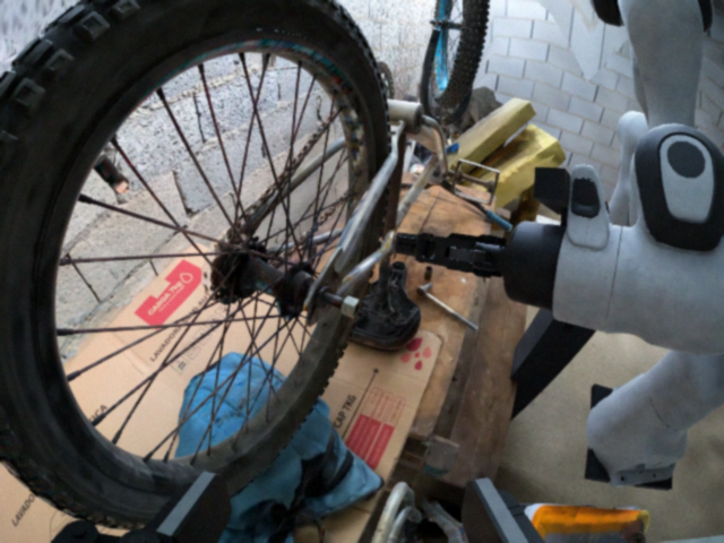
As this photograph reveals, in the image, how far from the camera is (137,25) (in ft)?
0.254

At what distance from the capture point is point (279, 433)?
0.360 m

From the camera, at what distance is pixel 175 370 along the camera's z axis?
0.644 meters

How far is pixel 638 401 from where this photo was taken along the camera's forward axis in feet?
0.955

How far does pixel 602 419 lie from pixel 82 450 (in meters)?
0.590

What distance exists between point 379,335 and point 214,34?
65.8 centimetres

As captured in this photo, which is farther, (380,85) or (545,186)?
(380,85)

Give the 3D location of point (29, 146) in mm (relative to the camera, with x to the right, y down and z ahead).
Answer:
(-112, -42, 60)

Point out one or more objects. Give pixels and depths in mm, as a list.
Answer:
- silver ratchet wrench (422, 292): 822 mm
- upside-down bicycle (108, 489): 118 mm
- metal chair frames (442, 519): 541 mm

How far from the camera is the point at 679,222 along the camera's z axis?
0.446 ft

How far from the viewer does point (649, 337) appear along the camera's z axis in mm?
164

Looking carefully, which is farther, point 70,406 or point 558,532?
point 558,532

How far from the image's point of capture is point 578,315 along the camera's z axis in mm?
205

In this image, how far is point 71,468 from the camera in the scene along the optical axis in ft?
0.308

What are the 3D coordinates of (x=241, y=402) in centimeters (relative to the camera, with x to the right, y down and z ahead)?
(-20.9, 22.7, 49.7)

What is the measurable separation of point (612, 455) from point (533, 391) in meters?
0.738

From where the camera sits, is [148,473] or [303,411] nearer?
[148,473]

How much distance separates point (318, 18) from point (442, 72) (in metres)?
0.881
